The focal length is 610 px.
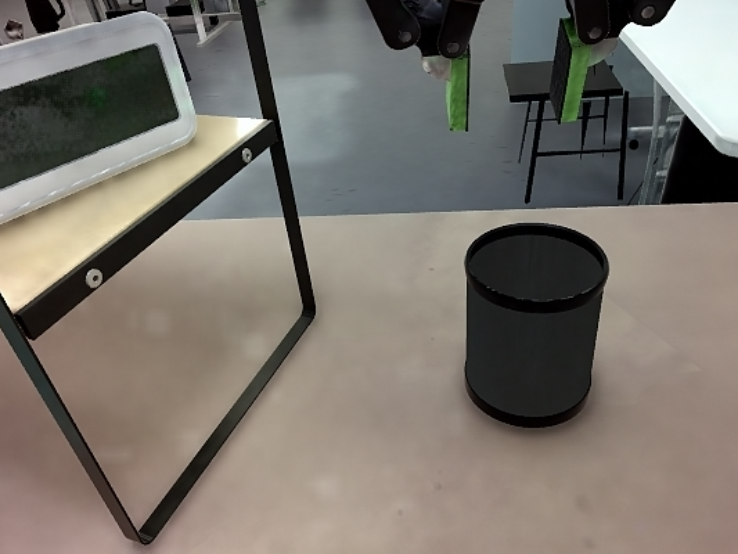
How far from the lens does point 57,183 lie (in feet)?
1.019

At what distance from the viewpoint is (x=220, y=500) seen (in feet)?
1.148

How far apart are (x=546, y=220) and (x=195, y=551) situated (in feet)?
1.300

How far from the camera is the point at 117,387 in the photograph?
43.4 centimetres

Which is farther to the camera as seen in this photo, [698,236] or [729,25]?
[729,25]

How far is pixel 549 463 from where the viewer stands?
0.348m

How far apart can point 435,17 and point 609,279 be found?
310 mm

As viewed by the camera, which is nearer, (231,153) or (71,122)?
(71,122)

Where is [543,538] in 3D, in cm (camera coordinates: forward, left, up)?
(31.2, -9.0, -13.4)

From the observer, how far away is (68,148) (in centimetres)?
31.1

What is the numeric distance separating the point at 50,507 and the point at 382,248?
31.6 cm

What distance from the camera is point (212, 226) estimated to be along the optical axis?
0.608 meters

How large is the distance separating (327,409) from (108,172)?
0.194m

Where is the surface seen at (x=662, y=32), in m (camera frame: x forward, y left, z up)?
(1.033, -0.501, 0.417)

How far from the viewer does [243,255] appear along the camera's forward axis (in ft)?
1.833

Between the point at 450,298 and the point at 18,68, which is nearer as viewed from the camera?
the point at 18,68

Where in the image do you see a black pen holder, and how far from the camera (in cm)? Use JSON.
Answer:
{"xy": [543, 302], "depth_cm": 31.1}

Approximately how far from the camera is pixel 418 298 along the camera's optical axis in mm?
482
